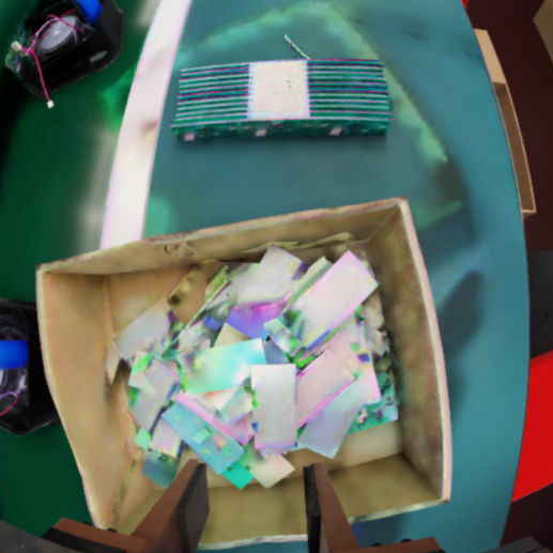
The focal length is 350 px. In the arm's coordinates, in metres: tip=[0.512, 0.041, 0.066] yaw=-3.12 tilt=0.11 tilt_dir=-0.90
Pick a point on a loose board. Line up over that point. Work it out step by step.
Loose board: pixel (278, 399)
Spot straight below the gripper: (273, 432)
Gap right in the image ≈ 0.003 m
Gap up in the image ≈ 0.023 m
Image right, in the arm's axes = (cos(yaw), sin(yaw)) = (cos(-3.12), sin(-3.12)) = (-1.000, -0.022)
Image up, in the arm's axes = (-sin(yaw), cos(yaw)) = (0.022, -1.000)
Move = gap right × image right + gap up × image up = 0.003 × (-1.000, -0.022) + 0.023 × (0.022, -1.000) = (-0.002, -0.023) m
Goal = tip + move = (0.512, 0.041) + (-0.002, -0.023) = (0.510, 0.018) m
Distance to move = √((-0.002)² + (-0.023)²) = 0.023 m
Lined up before moving (within 0.02 m)? 0.023 ≥ 0.02, so no
